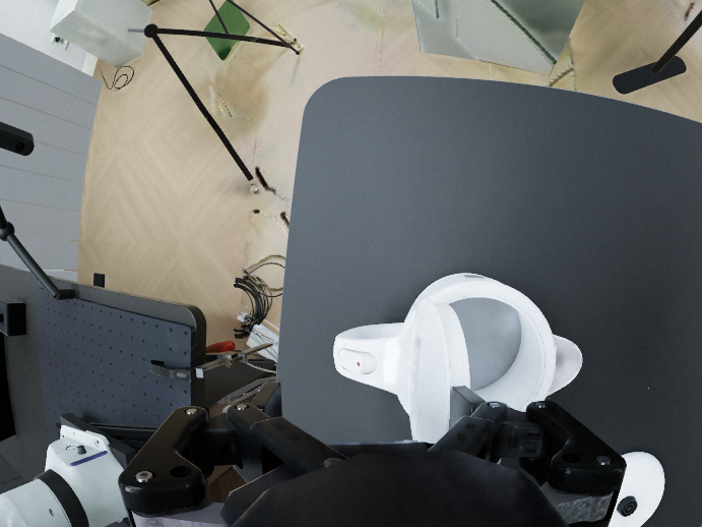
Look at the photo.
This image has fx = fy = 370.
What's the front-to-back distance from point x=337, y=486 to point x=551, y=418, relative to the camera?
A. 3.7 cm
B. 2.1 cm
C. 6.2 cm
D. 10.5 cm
C
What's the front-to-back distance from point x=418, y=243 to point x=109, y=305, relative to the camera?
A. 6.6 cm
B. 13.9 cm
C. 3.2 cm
B
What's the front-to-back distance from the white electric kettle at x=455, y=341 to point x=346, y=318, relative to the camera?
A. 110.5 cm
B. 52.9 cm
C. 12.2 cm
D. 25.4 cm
D
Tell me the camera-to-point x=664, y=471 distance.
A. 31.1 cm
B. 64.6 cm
A
